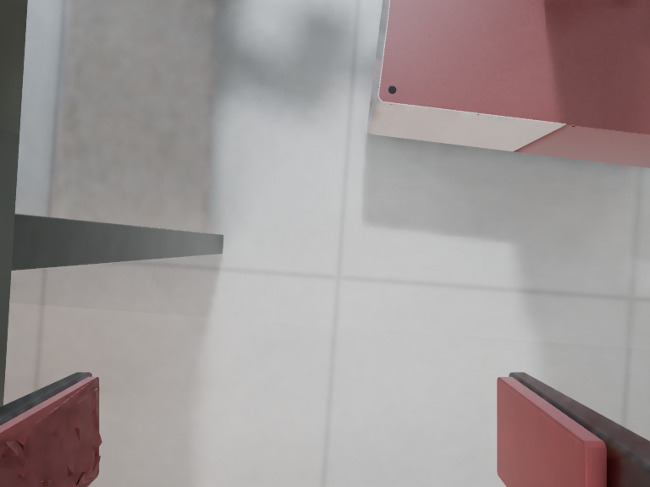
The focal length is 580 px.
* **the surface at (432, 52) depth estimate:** 88.0 cm
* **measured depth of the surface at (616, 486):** 7.9 cm
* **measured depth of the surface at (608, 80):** 87.8 cm
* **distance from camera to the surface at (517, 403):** 11.1 cm
